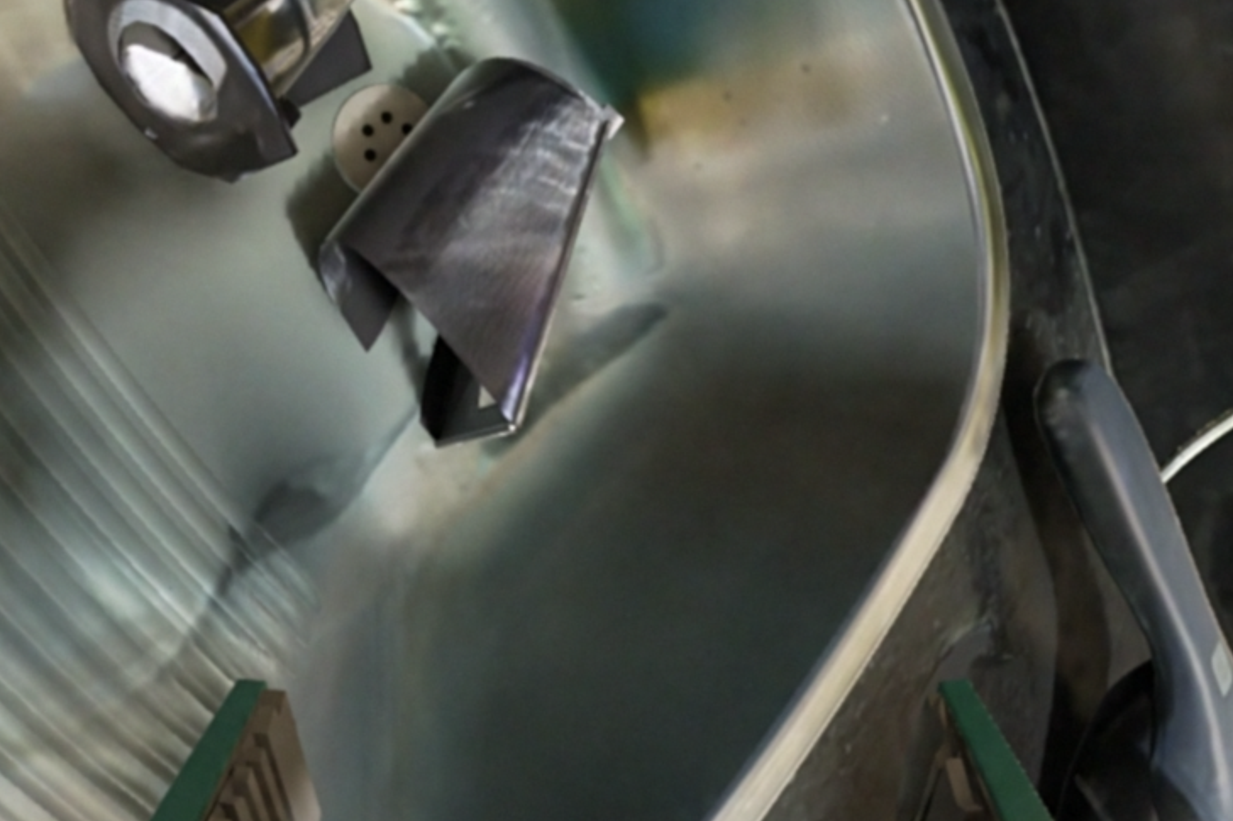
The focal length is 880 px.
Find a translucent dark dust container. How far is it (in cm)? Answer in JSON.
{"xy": [425, 222], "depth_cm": 29.3}
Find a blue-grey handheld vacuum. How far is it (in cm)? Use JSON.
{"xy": [1189, 737], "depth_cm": 33.5}
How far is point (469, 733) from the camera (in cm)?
31.1
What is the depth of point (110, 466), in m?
0.24
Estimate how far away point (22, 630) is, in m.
0.19
